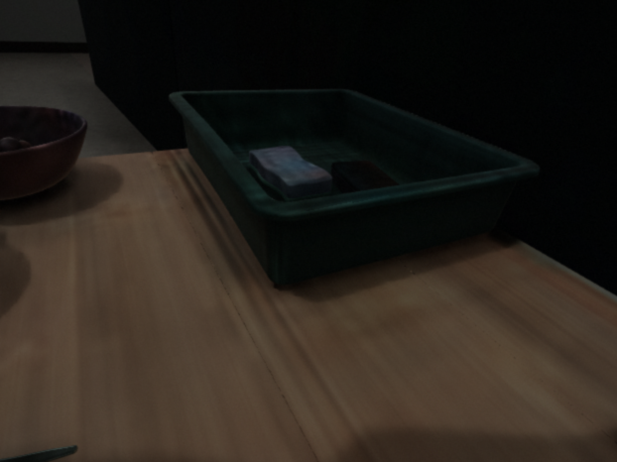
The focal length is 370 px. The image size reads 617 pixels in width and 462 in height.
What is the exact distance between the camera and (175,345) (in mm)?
229

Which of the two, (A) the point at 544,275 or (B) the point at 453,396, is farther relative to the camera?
(A) the point at 544,275

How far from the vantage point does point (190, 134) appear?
1.454 ft

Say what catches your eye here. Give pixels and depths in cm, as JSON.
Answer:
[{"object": "green tray", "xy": [326, 238], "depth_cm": 26.6}, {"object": "steel fork", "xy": [67, 450], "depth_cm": 15.0}]

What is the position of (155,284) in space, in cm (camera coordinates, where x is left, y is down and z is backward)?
(11.5, 4.0, -27.5)

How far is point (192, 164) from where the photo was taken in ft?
1.55

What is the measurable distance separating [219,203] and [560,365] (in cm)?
32.2

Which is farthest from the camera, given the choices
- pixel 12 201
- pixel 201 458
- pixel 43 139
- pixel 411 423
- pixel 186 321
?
pixel 43 139

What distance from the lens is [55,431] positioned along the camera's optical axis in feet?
0.59

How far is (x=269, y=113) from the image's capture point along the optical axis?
1.710 ft

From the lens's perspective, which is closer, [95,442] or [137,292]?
[95,442]

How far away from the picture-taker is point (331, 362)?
22.7 cm

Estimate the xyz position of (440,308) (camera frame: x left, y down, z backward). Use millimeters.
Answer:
(-100, 59, -276)

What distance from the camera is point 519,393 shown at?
21.8 cm

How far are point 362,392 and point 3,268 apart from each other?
0.908 ft

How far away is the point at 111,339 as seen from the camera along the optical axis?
229 millimetres

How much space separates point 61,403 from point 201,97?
38.2 cm

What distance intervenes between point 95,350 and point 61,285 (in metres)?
0.07
